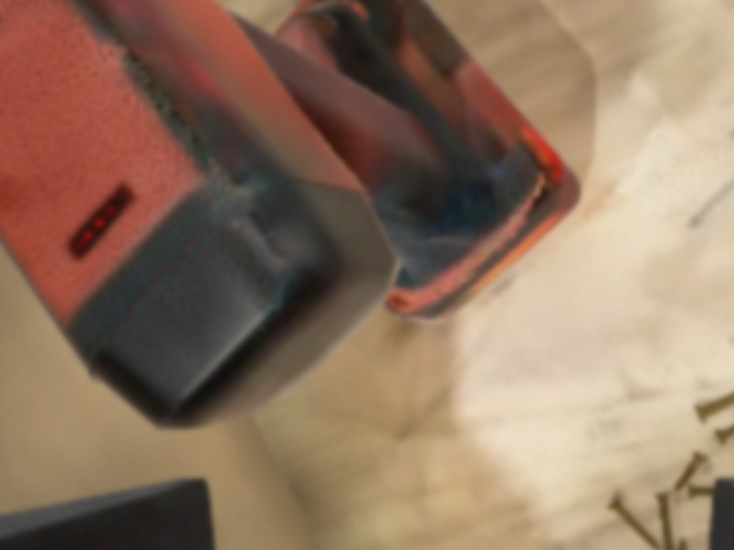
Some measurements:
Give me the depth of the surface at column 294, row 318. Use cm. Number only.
16.6
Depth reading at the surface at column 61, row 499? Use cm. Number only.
31.7
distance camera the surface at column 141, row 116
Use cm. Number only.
16.9
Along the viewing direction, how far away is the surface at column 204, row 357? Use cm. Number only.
16.6
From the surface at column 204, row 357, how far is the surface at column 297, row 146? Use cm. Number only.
4.3
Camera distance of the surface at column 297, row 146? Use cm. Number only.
18.6
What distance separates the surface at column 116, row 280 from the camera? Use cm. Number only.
17.1
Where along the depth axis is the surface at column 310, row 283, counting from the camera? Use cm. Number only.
16.4
